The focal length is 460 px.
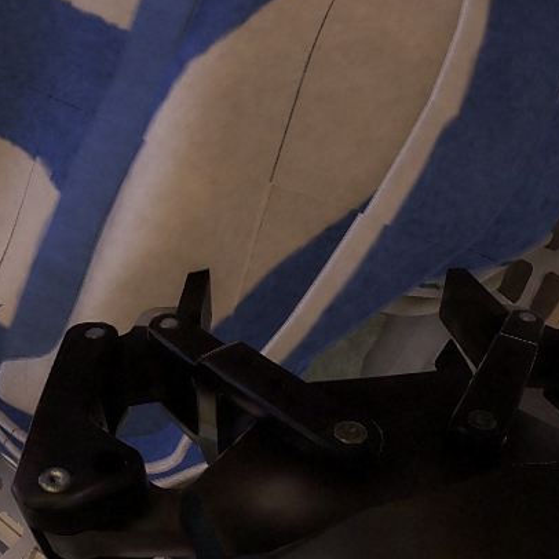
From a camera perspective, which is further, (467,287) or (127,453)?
(467,287)

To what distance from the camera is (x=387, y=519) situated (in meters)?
0.043

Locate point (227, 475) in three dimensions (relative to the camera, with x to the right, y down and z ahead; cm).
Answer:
(-0.9, 3.4, 7.4)

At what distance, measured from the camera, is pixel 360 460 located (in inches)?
2.83

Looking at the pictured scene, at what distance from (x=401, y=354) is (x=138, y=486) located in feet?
0.831

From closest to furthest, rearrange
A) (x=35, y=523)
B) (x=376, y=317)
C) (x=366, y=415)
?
(x=35, y=523)
(x=366, y=415)
(x=376, y=317)

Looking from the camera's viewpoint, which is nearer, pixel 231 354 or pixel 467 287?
pixel 231 354

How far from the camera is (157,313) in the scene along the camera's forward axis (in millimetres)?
129

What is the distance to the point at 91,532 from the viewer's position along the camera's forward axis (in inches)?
2.60

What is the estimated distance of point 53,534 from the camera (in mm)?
64

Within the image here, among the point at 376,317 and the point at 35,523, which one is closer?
the point at 35,523

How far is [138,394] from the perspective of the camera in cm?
11.3

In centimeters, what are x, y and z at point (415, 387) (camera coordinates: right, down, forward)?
(3.0, 2.4, 9.8)

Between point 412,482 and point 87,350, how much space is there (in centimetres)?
7.5

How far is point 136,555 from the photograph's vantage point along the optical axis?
0.071m

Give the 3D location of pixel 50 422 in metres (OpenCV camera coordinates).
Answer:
(-0.043, 0.028, 0.077)

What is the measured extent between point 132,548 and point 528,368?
0.088 m

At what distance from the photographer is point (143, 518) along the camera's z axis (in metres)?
0.070

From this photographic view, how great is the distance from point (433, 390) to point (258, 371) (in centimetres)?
3.9

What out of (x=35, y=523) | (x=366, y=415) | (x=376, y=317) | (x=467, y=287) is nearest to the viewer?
(x=35, y=523)

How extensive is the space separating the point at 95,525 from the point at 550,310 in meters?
0.269

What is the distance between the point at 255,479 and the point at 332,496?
1.3 centimetres

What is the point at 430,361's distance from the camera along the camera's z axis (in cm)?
28.6
